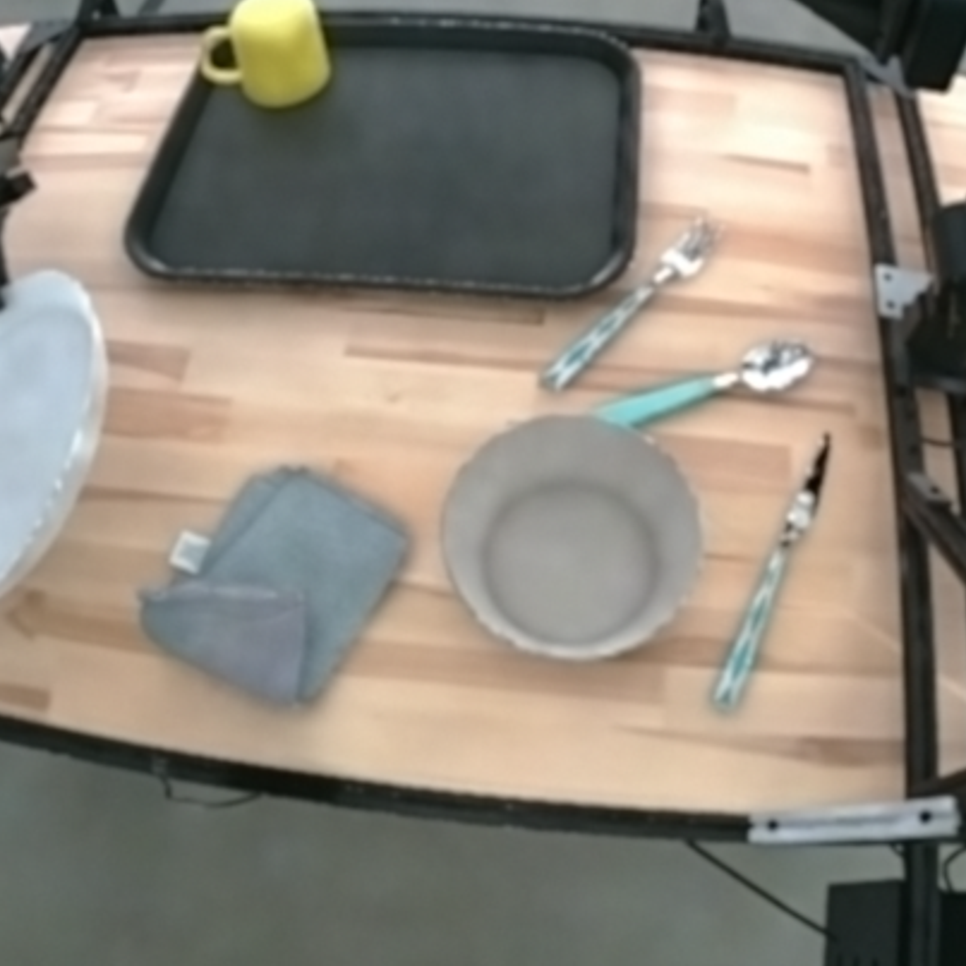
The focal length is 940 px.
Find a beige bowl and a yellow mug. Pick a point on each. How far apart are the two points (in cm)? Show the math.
Beige bowl: pixel (564, 581), depth ≈ 64.0 cm
Yellow mug: pixel (293, 63), depth ≈ 80.0 cm
Offset across the image ≈ 52.5 cm
Depth offset = 80.0 - 64.0 = 16.0 cm
Straight-line distance = √(offset across the image² + depth offset²) = √(52.5² + 16.0²) = 54.9 cm
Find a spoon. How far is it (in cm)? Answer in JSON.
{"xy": [780, 365], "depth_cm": 72.5}
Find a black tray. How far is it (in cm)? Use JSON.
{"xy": [550, 195], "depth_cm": 79.5}
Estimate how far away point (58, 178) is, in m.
0.798
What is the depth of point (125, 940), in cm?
122.7
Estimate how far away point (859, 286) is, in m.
0.772
